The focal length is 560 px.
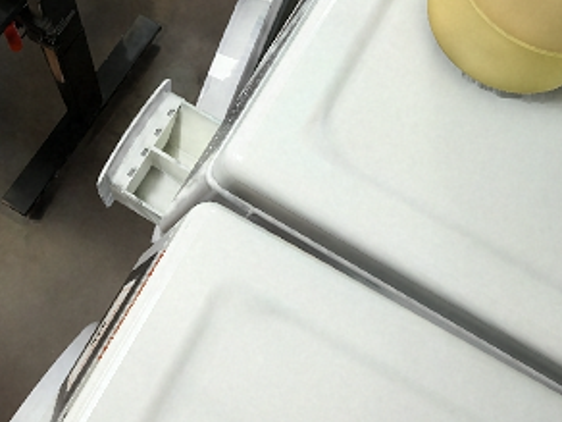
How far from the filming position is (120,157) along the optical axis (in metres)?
0.556

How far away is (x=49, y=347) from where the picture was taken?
1.278 m

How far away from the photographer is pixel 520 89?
0.310 m

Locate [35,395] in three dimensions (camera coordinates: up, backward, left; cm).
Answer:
(-19.4, -57.2, 26.0)

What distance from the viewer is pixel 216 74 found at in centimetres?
67.2

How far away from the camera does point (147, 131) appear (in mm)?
568

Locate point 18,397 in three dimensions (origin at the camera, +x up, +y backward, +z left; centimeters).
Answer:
(-42.6, -123.9, 60.4)

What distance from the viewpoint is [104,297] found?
1.331 metres

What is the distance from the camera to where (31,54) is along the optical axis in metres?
1.454

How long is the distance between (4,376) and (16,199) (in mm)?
410

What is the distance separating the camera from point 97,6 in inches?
60.10

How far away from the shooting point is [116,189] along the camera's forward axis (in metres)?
0.561

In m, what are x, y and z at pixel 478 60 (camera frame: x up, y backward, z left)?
(0.077, -0.299, -0.098)
